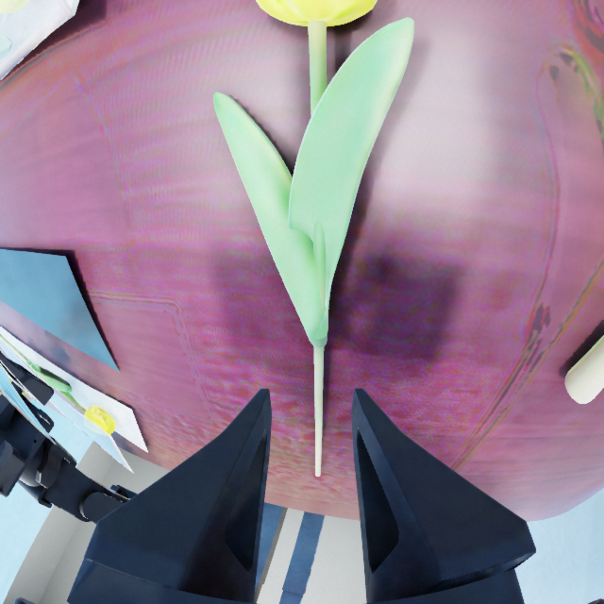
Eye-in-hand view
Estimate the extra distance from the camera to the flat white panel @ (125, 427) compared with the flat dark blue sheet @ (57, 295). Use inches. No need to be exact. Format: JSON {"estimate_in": 5}
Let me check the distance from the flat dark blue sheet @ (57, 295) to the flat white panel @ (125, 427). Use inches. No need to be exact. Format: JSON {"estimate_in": 8}
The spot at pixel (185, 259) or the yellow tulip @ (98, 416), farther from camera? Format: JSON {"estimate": "yellow tulip @ (98, 416)"}
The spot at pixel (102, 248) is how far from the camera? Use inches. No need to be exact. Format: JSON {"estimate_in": 6}
